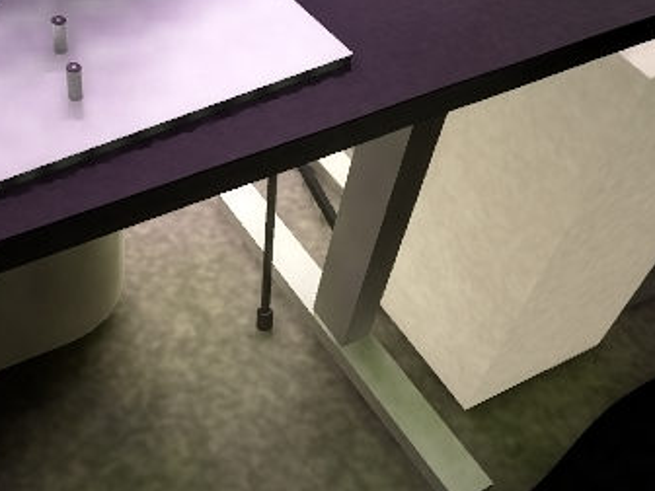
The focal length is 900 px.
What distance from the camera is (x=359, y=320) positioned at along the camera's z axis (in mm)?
1310

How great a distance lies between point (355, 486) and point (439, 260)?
13.09 inches

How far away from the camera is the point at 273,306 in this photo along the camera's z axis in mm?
1408

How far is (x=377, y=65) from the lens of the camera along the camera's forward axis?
1.706 ft

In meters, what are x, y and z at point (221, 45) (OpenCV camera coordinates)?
(-0.059, -0.110, 0.499)

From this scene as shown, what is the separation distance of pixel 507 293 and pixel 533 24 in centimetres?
64.1

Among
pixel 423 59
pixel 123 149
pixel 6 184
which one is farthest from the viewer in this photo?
pixel 423 59

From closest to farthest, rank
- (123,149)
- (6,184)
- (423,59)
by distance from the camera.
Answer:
(6,184)
(123,149)
(423,59)

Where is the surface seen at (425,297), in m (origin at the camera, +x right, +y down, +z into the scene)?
(0.141, 0.076, 1.331)

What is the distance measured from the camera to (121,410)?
1238 millimetres

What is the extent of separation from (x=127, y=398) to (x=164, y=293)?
0.657ft

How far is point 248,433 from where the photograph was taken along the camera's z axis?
1.25 meters

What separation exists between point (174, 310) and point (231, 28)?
2.969 feet

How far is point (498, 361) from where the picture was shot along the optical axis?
125.9 cm

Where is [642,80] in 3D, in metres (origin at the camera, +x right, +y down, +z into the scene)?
(0.297, -0.156, 0.906)

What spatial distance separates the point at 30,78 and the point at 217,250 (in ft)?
3.33

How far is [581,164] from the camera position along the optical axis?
39.45 inches

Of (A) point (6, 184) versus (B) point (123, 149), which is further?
(B) point (123, 149)

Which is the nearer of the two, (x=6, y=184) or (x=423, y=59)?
(x=6, y=184)

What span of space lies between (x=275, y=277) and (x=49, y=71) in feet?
3.23

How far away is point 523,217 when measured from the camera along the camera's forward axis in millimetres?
1104

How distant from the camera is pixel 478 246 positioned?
1.19 meters
